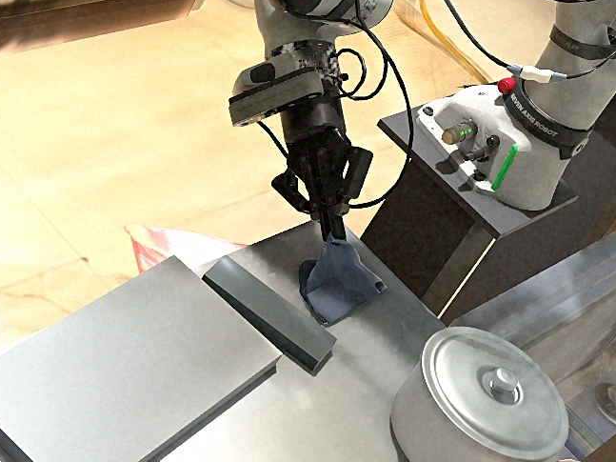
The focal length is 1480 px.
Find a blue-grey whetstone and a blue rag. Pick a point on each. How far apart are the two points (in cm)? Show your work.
Blue-grey whetstone: at (307, 341), depth ≈ 159.4 cm
Blue rag: at (337, 291), depth ≈ 169.0 cm
Gap in the image plane ≈ 5.3 cm
Depth gap = 169.0 - 159.4 = 9.6 cm
Distance = √(gap in the image plane² + depth gap²) = √(5.3² + 9.6²) = 11.0 cm
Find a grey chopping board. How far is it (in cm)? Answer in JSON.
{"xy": [171, 371], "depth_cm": 146.4}
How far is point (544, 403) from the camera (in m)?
1.568
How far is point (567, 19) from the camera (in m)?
1.933
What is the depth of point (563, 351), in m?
2.009
